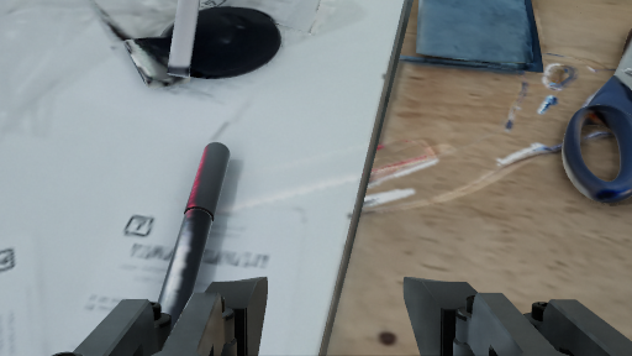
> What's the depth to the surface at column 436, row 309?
5.3 in
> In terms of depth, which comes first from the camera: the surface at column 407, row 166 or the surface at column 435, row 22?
the surface at column 407, row 166
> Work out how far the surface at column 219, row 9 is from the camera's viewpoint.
17.3 in
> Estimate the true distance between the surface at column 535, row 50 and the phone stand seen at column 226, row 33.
8.7 in
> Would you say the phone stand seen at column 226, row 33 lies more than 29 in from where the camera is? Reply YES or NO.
NO
